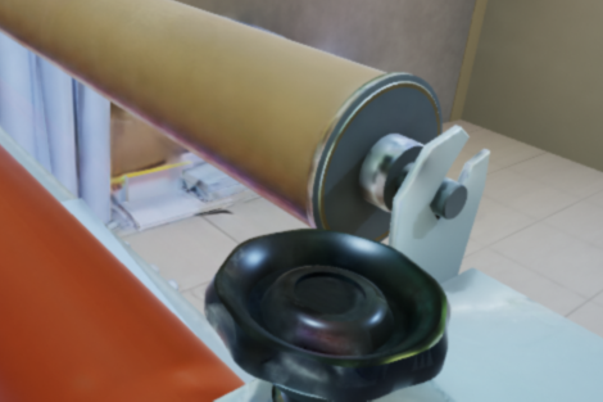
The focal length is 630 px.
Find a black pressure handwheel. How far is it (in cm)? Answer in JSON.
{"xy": [271, 305], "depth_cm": 19.6}
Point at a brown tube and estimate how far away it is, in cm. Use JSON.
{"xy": [173, 55], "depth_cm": 37.2}
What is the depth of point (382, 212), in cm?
32.3
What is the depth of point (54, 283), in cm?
37.4
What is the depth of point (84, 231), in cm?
45.2
